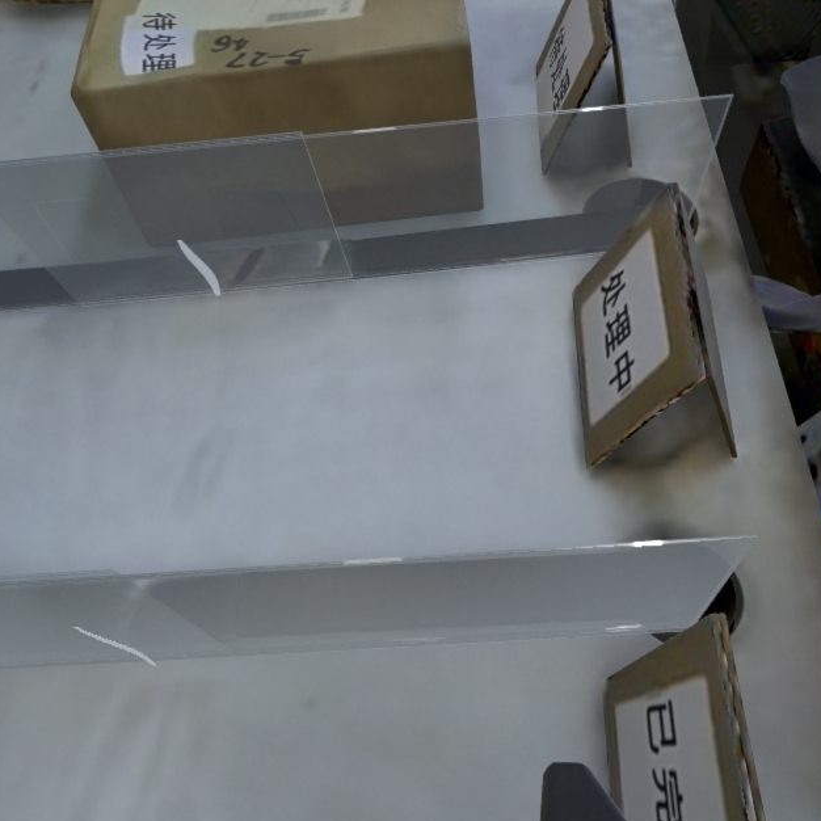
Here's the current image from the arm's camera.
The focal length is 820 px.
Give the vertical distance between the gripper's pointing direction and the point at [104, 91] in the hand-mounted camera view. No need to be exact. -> Up: 0.06 m
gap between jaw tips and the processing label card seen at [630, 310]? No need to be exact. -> 0.31 m
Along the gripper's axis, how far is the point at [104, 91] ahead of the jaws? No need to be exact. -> 0.37 m
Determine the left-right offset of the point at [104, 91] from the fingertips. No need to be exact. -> Left: 0.18 m
